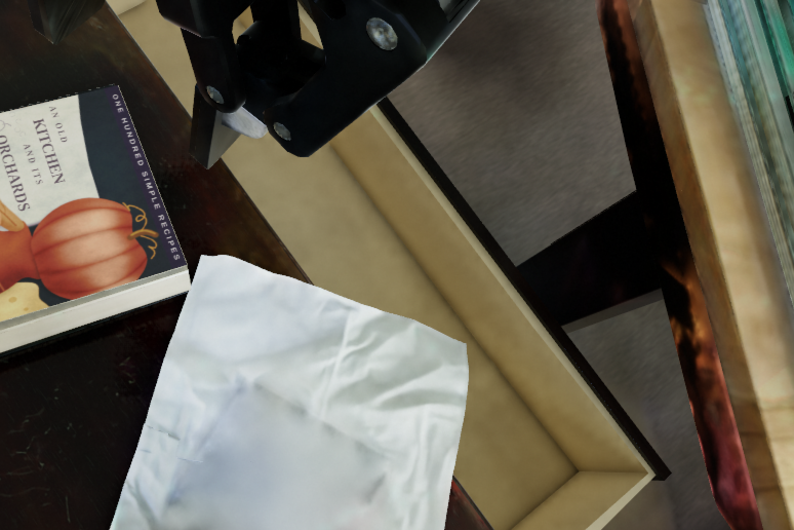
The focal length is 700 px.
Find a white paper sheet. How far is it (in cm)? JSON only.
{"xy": [354, 425], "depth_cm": 47.9}
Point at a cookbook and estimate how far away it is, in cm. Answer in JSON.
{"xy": [104, 238], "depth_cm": 41.0}
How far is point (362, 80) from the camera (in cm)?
12.5
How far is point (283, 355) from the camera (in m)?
0.48
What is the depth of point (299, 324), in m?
0.48
